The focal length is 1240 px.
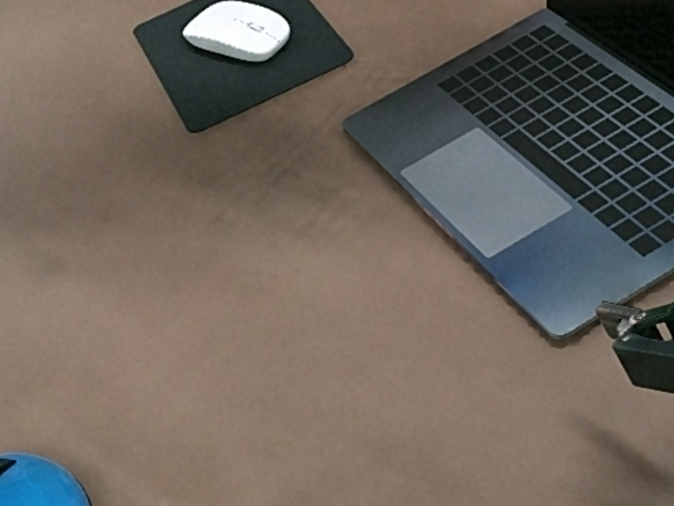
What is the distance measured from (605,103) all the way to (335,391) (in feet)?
1.041

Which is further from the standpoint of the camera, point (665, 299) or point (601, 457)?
point (665, 299)

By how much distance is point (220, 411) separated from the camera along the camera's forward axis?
0.860 metres

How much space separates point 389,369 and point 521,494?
13.5cm

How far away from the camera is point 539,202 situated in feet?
2.980

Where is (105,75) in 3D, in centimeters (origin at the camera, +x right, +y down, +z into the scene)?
(-22.5, -17.2, 119.0)

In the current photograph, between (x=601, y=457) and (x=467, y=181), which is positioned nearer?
(x=601, y=457)

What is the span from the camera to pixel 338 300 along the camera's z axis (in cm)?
90.6

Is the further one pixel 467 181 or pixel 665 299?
pixel 467 181

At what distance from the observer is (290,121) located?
1.066 meters

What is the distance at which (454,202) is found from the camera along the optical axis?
0.930 m

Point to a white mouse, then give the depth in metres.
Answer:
[267,27], 1.136 metres

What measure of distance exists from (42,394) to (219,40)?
390 millimetres

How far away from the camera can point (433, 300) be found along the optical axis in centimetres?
88.3

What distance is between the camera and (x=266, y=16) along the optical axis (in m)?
1.145

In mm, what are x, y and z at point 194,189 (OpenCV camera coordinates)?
(-119, -53, 1035)

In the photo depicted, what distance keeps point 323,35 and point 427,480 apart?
49.9 cm

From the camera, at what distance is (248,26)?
3.733 ft
